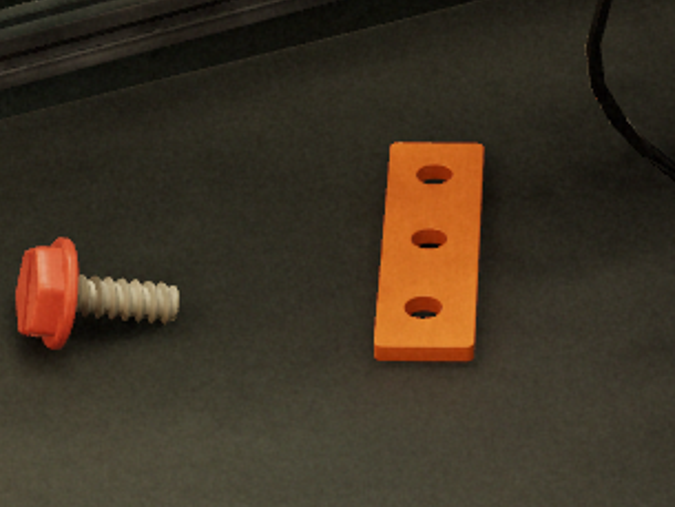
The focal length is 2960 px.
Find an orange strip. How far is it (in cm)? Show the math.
Location: (423, 339)
Edge pixels: (383, 250), (477, 254)
Span in pixels = √((477 − 383)² + (254 − 250)²) = 94 px
True span ≈ 2.9 cm
Distance = focal length × true span ÷ span in pixels = 2960 × 2.9 ÷ 94 = 91.3 cm
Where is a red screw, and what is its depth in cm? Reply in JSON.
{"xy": [49, 313], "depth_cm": 87.9}
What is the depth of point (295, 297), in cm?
90.8
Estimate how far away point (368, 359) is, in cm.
88.1
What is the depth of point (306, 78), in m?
1.006
